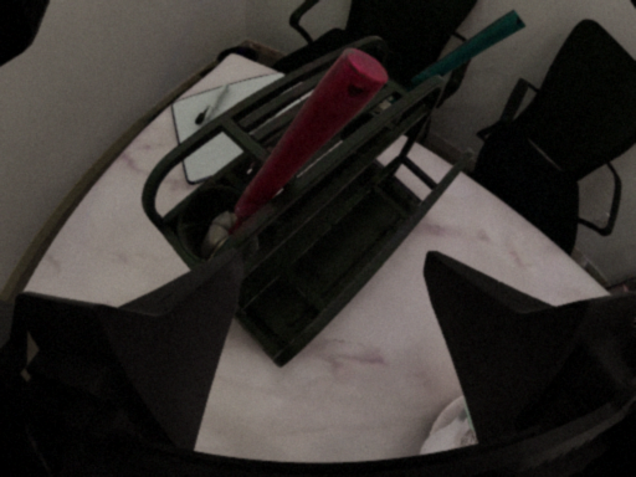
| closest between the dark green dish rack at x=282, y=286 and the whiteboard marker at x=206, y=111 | The dark green dish rack. |
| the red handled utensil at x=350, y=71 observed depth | 4.2 inches. |
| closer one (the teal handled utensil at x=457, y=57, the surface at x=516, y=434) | The surface at x=516, y=434. |
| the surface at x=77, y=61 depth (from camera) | 29.8 inches. |
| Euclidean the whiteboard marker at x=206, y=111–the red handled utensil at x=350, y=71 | 19.5 inches. |
